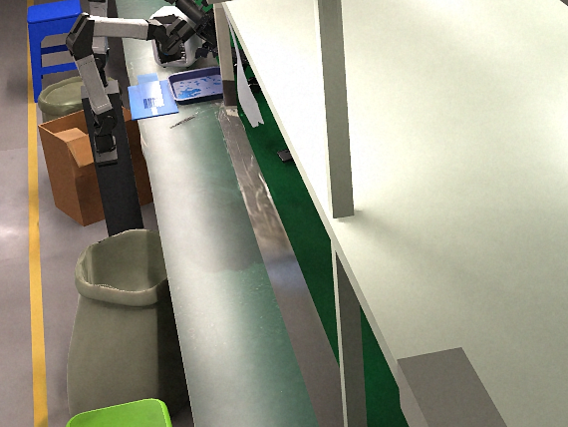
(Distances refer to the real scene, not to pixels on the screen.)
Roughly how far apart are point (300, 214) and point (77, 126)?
2064mm

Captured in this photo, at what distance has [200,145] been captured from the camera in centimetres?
388.3

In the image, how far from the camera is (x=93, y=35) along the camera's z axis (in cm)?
370.7

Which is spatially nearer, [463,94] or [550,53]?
[463,94]

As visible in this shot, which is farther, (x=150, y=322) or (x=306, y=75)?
(x=150, y=322)

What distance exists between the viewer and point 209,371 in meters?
2.721

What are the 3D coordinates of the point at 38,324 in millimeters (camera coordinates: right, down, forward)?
(-900, 407, 4376)

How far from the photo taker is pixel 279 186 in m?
3.584

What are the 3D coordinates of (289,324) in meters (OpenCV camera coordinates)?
(0.013, 0.266, 2.861)

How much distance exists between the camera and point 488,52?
2.914m

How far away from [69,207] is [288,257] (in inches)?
86.03

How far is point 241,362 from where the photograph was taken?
2.739m

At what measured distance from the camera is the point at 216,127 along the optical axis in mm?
4004

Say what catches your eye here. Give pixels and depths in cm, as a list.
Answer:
- hanging white strip (251,115): 382.9 cm
- blue mat (149,97): 430.4 cm
- post (223,40): 402.7 cm
- blue tray (198,77): 443.8 cm

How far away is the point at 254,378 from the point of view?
2.677m

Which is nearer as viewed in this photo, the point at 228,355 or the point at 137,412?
the point at 228,355

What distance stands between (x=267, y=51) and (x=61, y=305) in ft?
5.924

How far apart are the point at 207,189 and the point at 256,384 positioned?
1.045 metres
